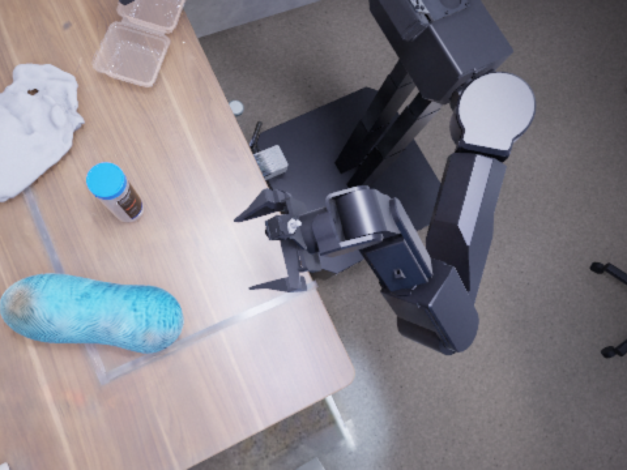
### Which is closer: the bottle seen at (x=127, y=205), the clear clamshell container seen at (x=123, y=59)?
the bottle

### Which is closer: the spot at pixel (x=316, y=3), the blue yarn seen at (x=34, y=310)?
the blue yarn seen at (x=34, y=310)

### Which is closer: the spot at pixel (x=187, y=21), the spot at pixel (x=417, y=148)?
the spot at pixel (x=187, y=21)

